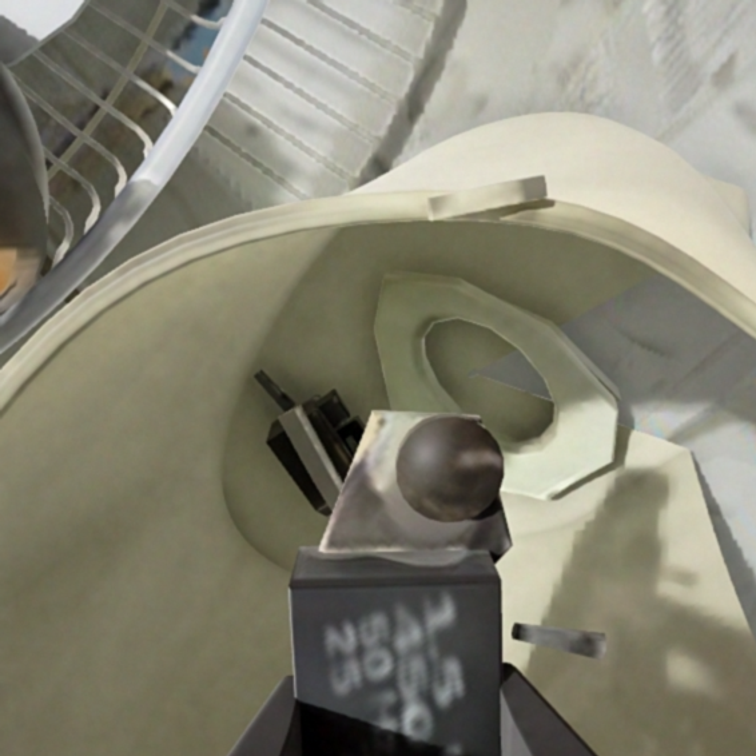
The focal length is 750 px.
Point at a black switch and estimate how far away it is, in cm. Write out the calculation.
Position in the image: (318, 430)
Edges: (276, 456), (345, 406)
Size in pixels = √((345 − 276)² + (456 − 406)²) = 85 px
Actual size ≈ 2.7 cm
Distance = focal length × actual size / size in pixels = 750 × 2.7 / 85 = 23.8 cm
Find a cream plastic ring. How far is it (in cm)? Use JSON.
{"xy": [567, 378], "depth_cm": 23.6}
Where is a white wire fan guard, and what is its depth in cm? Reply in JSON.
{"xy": [118, 210], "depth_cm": 18.1}
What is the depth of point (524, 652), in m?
0.218
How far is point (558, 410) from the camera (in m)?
0.243
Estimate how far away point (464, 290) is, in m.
0.225
